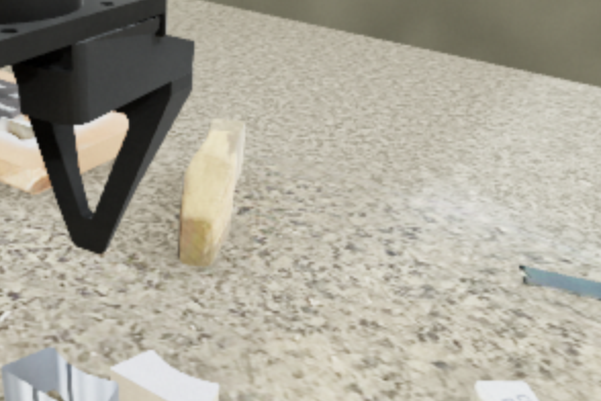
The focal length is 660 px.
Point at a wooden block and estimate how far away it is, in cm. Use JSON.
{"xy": [213, 205], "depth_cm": 37.2}
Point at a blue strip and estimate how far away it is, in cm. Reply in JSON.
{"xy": [565, 285], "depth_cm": 38.6}
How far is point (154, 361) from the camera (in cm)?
28.2
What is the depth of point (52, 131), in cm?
24.5
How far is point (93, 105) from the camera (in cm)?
17.8
